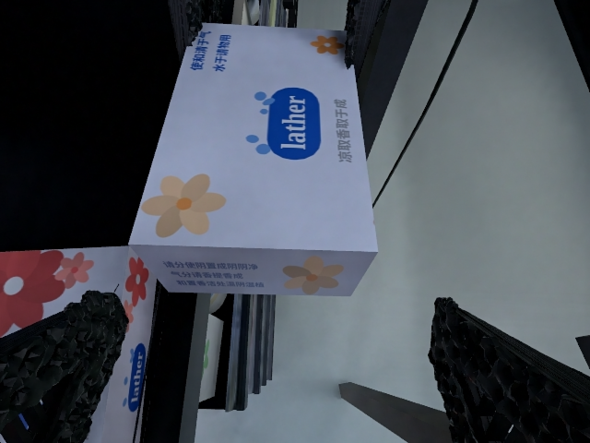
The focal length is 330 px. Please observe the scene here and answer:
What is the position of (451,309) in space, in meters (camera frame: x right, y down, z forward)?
(0.041, 0.023, 0.087)

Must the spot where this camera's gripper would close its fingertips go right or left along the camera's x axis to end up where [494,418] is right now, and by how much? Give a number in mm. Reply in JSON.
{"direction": "right", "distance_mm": 50}

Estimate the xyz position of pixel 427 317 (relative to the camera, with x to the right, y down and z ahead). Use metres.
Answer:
(0.498, 0.359, 1.249)

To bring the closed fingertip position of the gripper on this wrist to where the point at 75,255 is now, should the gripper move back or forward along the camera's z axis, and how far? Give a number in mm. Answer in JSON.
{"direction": "forward", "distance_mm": 34}

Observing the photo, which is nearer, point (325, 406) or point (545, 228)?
point (325, 406)

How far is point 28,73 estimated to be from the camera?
0.212m

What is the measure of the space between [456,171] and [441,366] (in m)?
1.593

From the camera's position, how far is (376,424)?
111.0 centimetres

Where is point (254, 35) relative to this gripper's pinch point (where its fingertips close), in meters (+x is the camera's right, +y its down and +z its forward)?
(-0.010, -0.097, 0.026)

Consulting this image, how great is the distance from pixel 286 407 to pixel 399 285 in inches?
23.77

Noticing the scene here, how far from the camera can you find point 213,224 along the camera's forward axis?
0.271 ft

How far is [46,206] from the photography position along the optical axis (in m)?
0.176

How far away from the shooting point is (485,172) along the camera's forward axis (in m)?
1.504

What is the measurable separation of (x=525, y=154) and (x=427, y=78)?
601mm

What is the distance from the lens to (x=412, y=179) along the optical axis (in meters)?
1.482

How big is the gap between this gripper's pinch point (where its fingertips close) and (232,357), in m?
0.266

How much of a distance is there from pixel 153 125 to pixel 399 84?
5.737ft

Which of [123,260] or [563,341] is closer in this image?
[123,260]

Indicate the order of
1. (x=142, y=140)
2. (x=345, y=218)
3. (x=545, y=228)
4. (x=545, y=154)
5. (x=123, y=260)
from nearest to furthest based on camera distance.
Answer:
(x=345, y=218), (x=123, y=260), (x=142, y=140), (x=545, y=228), (x=545, y=154)

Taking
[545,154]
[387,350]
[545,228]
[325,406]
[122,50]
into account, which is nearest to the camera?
[122,50]

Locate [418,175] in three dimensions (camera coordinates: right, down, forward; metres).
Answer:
(0.553, -0.205, 1.490)

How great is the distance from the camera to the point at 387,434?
1099mm

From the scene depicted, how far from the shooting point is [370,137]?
1.842ft

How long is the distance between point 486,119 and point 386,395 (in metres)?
1.468

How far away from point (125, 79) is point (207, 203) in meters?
0.175

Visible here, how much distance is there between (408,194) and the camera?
145.3 cm

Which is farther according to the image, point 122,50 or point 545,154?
point 545,154
